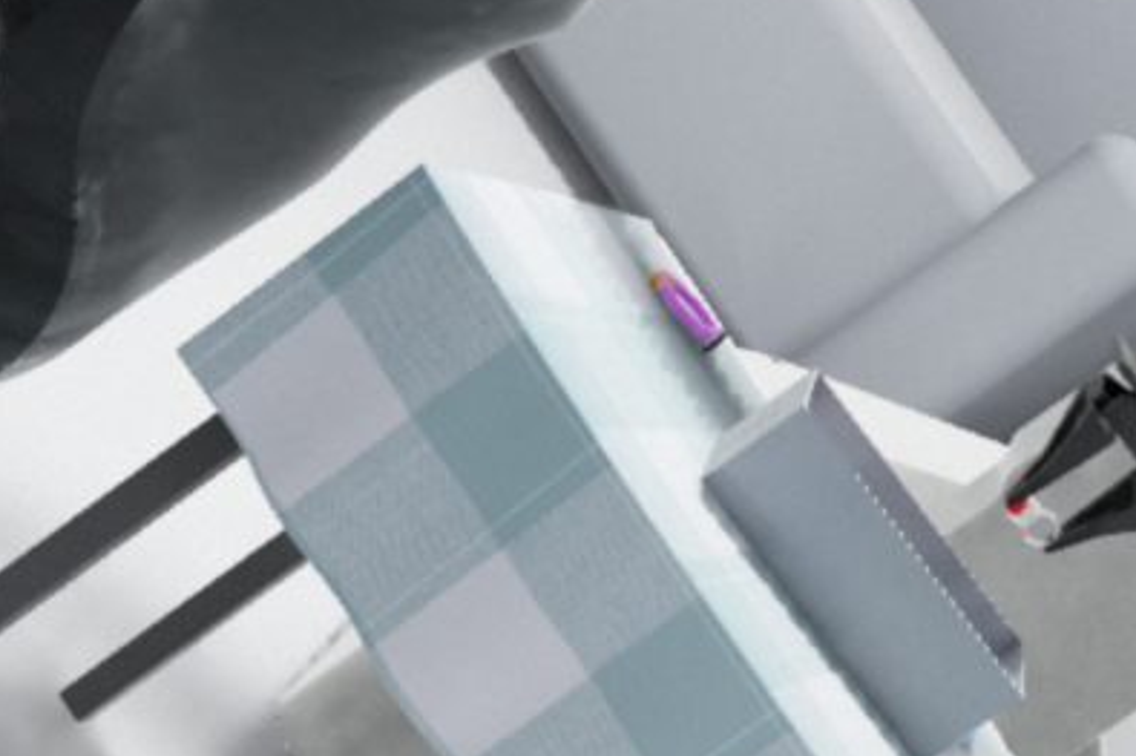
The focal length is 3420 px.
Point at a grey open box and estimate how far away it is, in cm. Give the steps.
Pixel: (832, 556)
Opposite edges: (751, 414), (982, 723)
Size in the image = sqrt((982 - 751)^2 + (723 - 414)^2) = 386 px
True size ≈ 19.7 cm
Distance = focal length * true size / size in the image = 3420 * 19.7 / 386 = 174.5 cm
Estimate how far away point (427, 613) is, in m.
1.601
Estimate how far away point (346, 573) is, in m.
1.613
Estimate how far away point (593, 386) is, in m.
1.637
